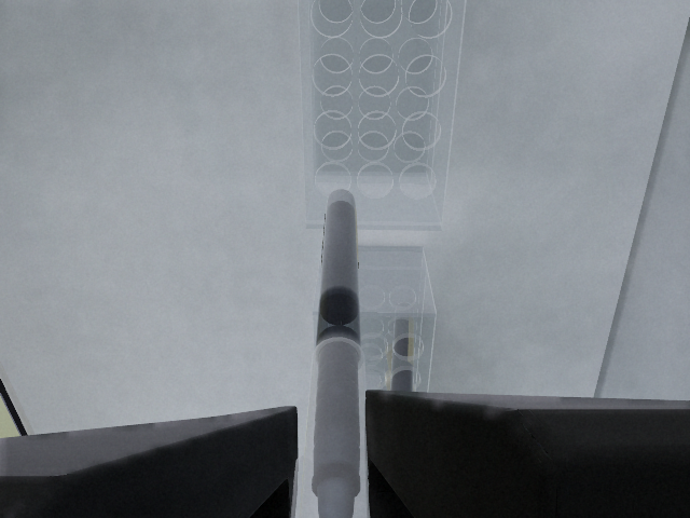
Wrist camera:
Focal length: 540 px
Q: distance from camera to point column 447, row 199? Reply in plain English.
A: About 24.9cm.
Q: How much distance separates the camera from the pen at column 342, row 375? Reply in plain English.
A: I'd say 9.9cm.
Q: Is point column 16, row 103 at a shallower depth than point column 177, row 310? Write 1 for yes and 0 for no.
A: 1
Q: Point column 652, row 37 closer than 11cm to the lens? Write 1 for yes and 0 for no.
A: 0
